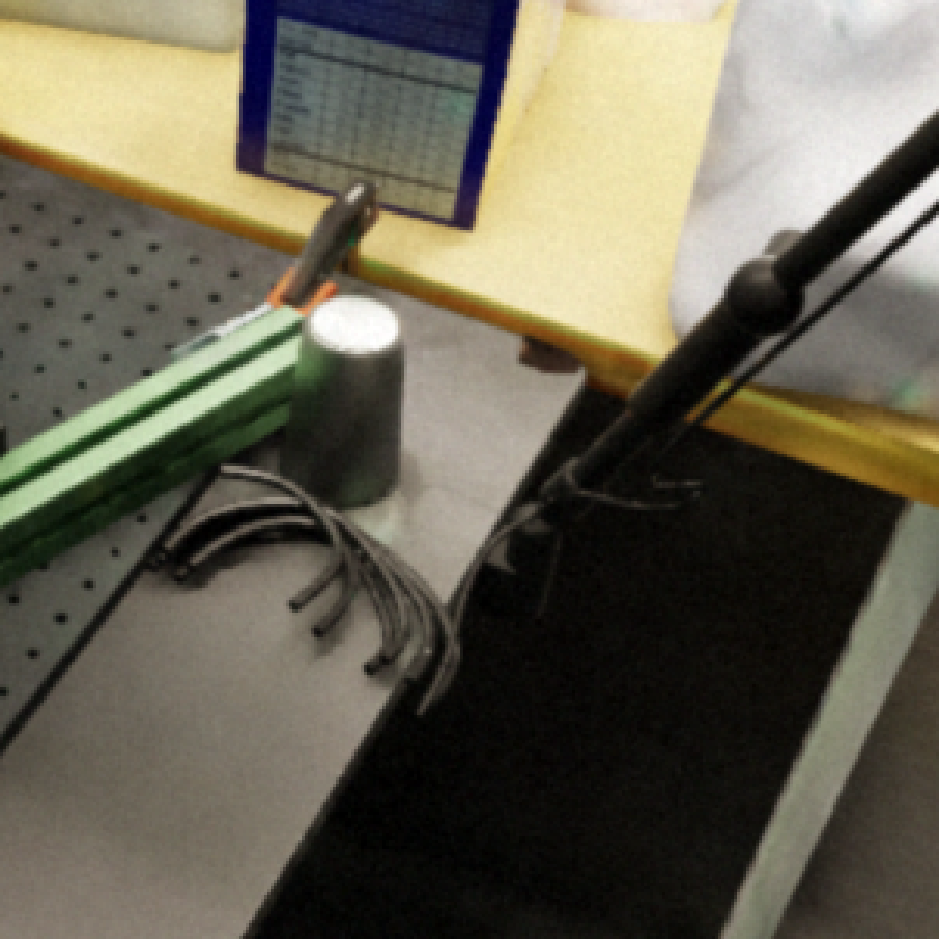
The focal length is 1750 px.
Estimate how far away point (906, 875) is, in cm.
170.8
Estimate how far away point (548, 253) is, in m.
1.064
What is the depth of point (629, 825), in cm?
171.8
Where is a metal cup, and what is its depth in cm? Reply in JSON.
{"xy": [343, 380], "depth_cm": 84.1}
